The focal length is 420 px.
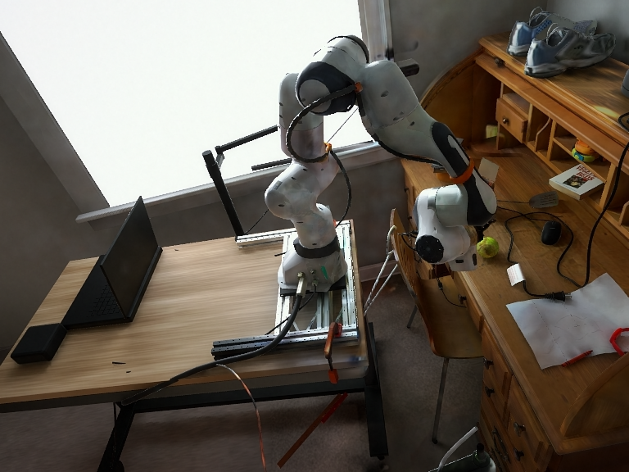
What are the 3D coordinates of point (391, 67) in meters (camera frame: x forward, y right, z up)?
(0.815, 0.148, 0.325)

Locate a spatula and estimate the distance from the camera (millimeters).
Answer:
(535, 199), 1443 millimeters

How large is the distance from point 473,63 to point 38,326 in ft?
5.898

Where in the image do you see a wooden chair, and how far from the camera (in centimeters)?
(457, 324), 157.5 centimeters

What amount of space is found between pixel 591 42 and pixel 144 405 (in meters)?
2.104

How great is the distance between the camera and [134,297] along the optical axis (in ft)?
4.717

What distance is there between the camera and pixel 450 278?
1720mm

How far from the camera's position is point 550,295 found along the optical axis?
1.129 m

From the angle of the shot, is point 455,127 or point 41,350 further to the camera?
point 455,127

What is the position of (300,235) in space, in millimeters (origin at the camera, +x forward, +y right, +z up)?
(1202, -38, 1)

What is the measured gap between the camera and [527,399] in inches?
38.95

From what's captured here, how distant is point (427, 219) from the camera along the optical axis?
97.1 centimetres

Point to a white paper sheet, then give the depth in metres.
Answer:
(593, 302), 1.088 metres

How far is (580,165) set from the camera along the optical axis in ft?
4.148

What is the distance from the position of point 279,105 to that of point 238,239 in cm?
73.6

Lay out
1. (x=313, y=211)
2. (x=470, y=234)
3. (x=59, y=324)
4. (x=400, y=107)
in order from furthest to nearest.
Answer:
1. (x=59, y=324)
2. (x=313, y=211)
3. (x=470, y=234)
4. (x=400, y=107)

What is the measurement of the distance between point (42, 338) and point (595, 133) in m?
1.681

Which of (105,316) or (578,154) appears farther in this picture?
(105,316)

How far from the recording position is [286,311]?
1251mm

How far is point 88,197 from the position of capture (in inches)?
72.40

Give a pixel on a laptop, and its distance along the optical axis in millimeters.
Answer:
(106, 296), 1478 millimeters
